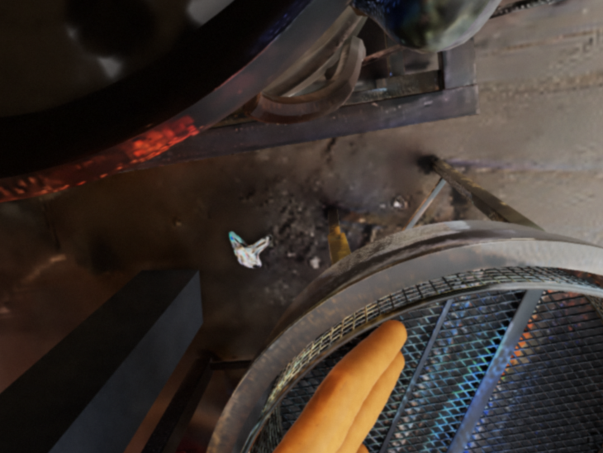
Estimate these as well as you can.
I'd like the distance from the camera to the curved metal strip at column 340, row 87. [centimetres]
roughly 49.7 centimetres
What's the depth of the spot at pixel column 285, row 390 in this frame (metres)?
roughly 0.383 metres
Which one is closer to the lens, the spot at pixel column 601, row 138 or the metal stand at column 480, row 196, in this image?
the metal stand at column 480, row 196
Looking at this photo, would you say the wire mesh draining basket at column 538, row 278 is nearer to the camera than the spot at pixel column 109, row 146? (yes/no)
no
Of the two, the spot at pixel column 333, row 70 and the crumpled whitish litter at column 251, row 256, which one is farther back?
the crumpled whitish litter at column 251, row 256
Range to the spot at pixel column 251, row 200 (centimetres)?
roughly 123.4 centimetres
